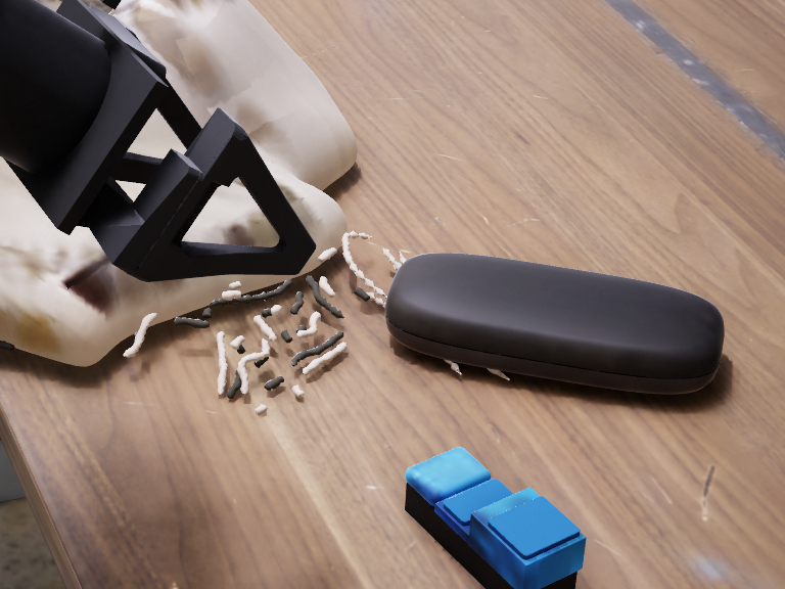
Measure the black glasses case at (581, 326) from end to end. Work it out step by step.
Actual span ≈ 15.9 cm
Edge pixels: (387, 294), (722, 350)
Span in the image = √((722 - 387)² + (350 - 294)²) = 340 px
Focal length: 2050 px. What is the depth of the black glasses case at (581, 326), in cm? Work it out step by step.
Depth = focal length × actual span / span in the image = 2050 × 15.9 / 340 = 95.9 cm
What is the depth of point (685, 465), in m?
0.92
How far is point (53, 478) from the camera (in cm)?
89.9
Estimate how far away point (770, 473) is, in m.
0.92
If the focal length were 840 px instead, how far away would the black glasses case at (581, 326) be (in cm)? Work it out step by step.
Depth = focal length × actual span / span in the image = 840 × 15.9 / 340 = 39.3 cm
